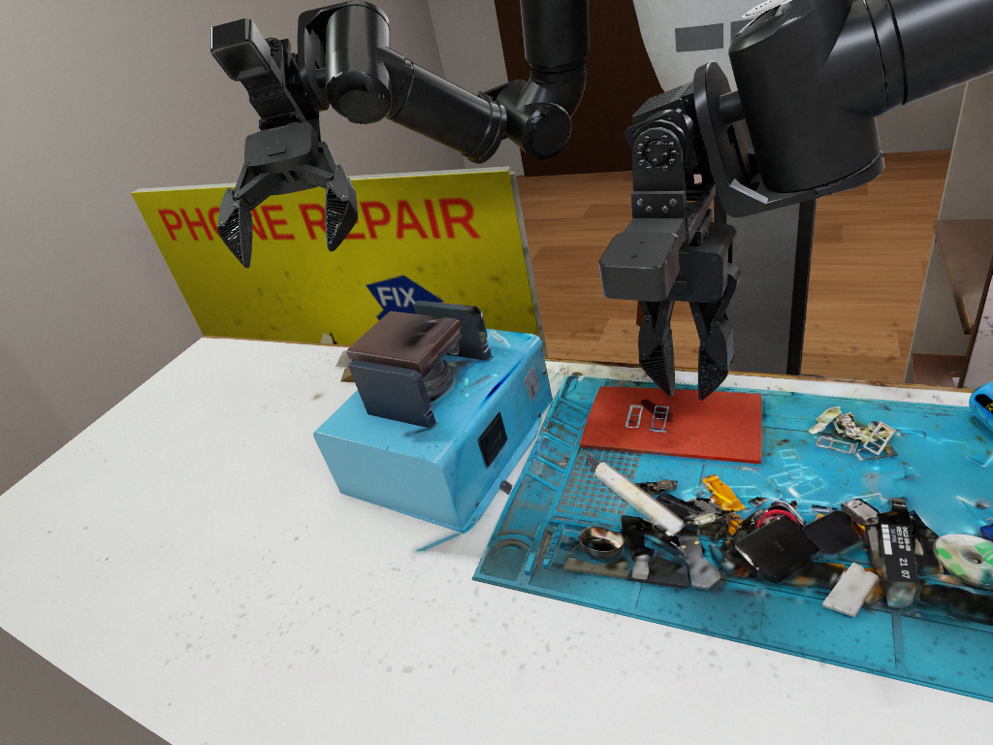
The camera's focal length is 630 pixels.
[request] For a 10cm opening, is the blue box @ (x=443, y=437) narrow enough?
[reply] No.
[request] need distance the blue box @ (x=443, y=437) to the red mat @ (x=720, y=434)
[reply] It comes to 27.9cm.
